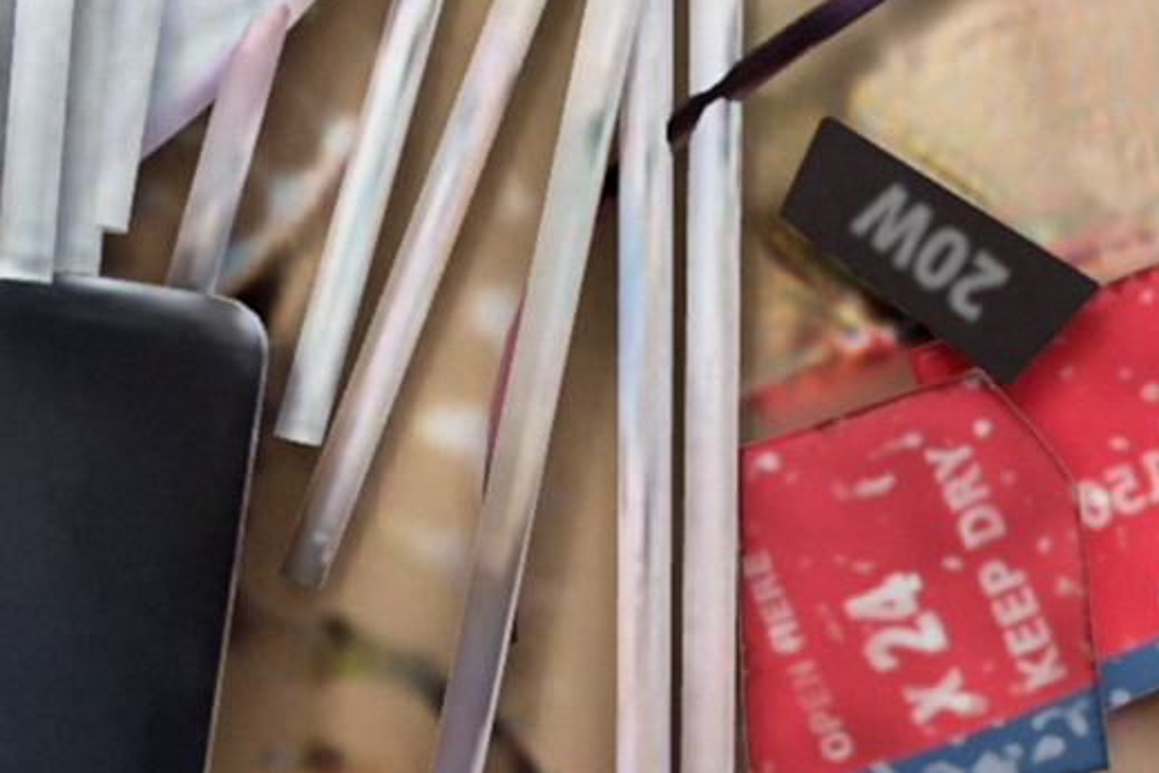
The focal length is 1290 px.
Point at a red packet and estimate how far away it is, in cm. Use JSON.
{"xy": [972, 588], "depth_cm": 18.9}
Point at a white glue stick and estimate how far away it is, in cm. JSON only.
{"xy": [650, 387], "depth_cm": 18.8}
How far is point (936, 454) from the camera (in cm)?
18.9
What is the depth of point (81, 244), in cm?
17.8
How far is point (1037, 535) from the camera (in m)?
0.19
